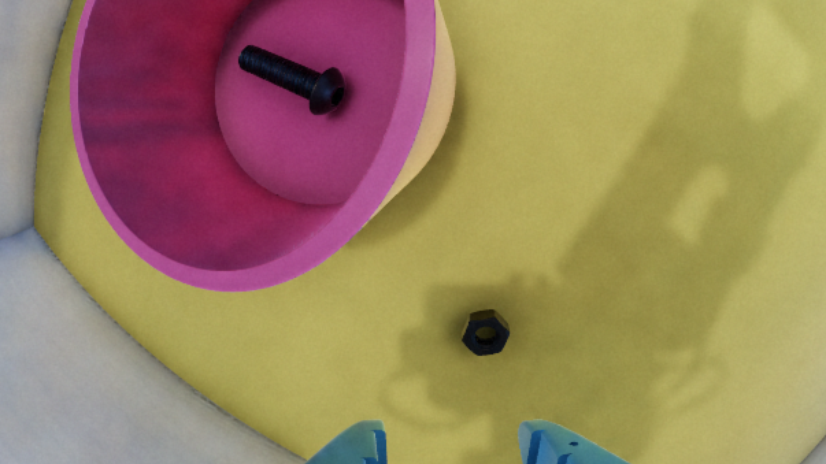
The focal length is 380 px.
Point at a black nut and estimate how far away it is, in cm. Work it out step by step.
Pixel: (489, 345)
Edge pixels: (461, 332), (509, 332)
Size in the image = 509 - 461 = 48 px
Actual size ≈ 1.5 cm
Depth = focal length · actual size / size in the image = 380 · 1.5 / 48 = 11.9 cm
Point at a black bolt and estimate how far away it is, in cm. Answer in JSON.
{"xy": [308, 88], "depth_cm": 9.2}
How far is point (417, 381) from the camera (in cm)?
12.6
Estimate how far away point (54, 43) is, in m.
0.113
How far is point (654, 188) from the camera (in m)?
0.101
